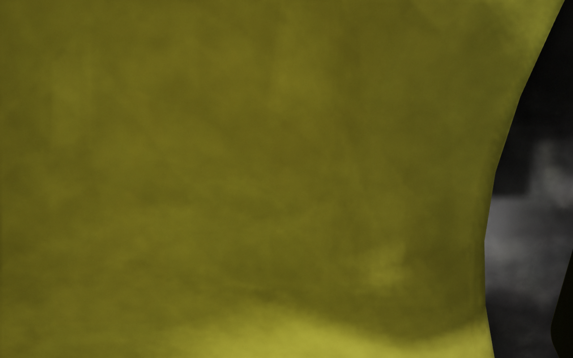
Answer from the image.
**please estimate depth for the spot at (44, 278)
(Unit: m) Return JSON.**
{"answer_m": 0.079}

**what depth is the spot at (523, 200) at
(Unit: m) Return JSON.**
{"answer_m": 0.107}

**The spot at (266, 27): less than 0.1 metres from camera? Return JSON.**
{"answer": true}

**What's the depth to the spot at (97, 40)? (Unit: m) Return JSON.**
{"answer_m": 0.069}

